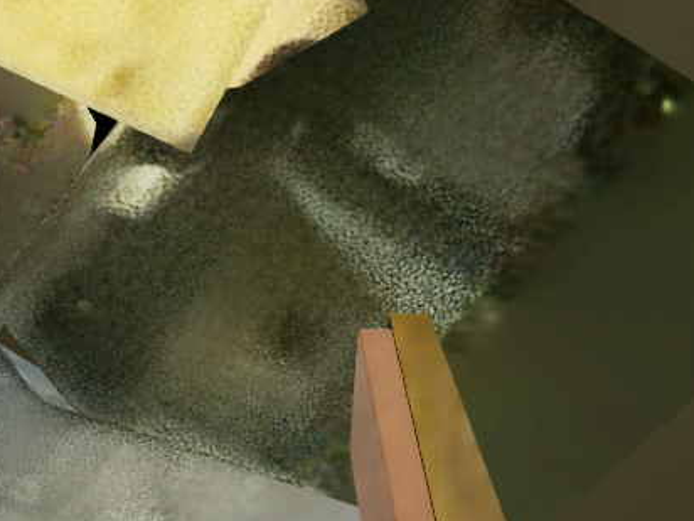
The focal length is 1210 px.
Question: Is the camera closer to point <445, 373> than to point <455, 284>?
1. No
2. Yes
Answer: 2. Yes

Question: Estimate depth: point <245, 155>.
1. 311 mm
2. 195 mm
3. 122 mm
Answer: 1. 311 mm

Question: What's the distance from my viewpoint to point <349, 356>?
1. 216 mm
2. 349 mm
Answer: 2. 349 mm

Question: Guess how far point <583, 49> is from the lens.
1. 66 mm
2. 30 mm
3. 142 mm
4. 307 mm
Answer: 4. 307 mm

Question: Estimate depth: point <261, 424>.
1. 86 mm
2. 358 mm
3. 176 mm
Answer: 2. 358 mm

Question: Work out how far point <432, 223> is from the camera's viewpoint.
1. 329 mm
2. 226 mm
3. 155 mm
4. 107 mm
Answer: 1. 329 mm

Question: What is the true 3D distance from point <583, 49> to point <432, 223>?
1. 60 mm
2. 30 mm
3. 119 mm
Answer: 1. 60 mm

